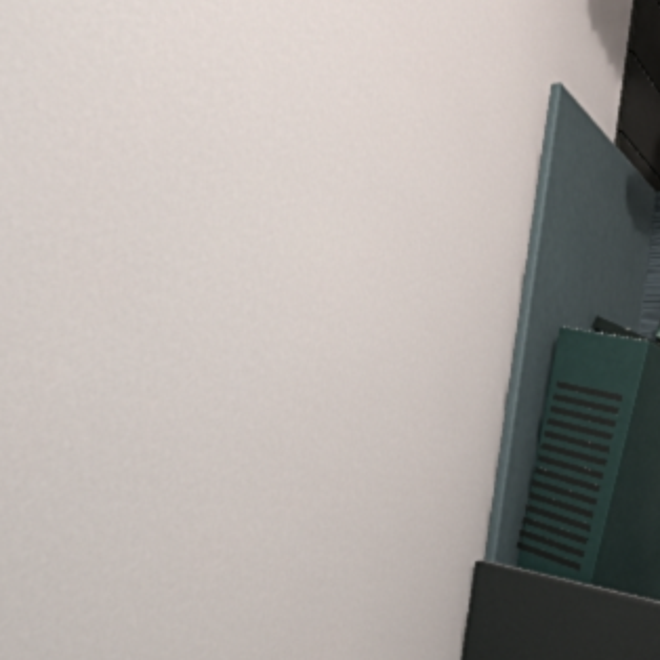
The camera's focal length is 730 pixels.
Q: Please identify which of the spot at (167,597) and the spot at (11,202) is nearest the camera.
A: spot at (11,202)
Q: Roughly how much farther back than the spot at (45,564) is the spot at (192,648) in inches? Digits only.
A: 2.6
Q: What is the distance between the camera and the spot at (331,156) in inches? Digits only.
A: 23.3
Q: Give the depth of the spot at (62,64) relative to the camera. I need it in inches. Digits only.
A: 17.6
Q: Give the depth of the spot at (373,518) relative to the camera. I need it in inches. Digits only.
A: 25.0
